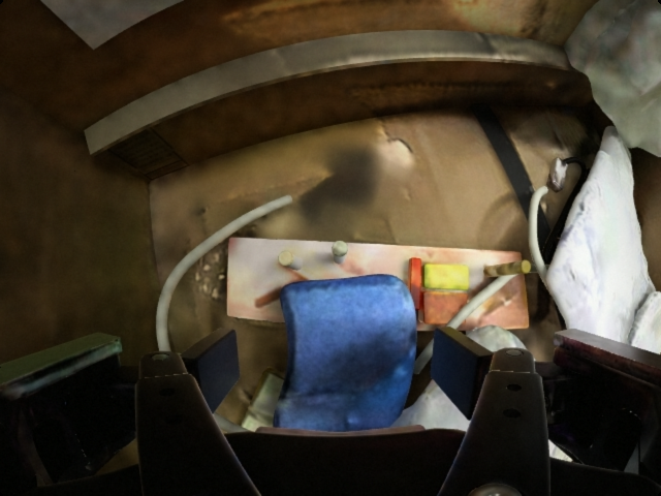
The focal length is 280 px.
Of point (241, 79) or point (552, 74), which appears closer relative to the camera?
point (241, 79)

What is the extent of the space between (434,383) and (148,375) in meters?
0.124

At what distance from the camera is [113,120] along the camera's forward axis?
0.111 meters

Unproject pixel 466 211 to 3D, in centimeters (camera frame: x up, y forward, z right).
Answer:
(2.6, 18.5, 9.7)

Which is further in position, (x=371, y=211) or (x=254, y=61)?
(x=371, y=211)

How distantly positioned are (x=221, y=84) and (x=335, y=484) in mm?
150

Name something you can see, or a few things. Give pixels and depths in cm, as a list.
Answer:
- white cloth [608,265]: 12.6 cm
- blue sponge [329,338]: 13.2 cm

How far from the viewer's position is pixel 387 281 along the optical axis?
0.457 ft

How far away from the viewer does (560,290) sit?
122mm

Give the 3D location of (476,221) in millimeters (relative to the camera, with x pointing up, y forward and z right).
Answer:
(19, 184, 105)

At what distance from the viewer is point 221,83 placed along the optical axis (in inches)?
4.50

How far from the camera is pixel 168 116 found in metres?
0.117

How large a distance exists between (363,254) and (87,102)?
18.2 cm

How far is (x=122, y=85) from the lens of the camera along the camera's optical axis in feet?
0.315

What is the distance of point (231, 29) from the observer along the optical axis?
9.2cm

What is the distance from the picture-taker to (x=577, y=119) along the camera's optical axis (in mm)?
196

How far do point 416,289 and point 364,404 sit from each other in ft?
0.233

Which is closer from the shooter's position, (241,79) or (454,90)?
(241,79)
